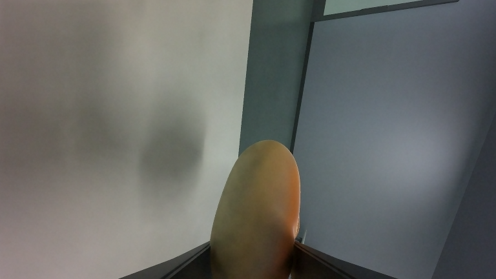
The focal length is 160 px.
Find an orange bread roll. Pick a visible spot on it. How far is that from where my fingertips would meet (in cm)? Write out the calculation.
Where the fingertips would meet: at (250, 247), depth: about 8.5 cm
Orange bread roll: at (253, 221), depth: about 6.4 cm
Ahead = object depth - fingertip depth = 6.4 - 8.5 = -2.1 cm
Right of the fingertips: about 0.1 cm
Down from the fingertips: about -2.4 cm
Straight-line distance = sqrt(ahead^2 + right^2 + down^2) = sqrt((-2.1)^2 + 0.1^2 + (-2.4)^2) = 3.2 cm
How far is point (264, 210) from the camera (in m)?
0.067
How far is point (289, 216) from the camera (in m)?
0.071
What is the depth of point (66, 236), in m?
0.117
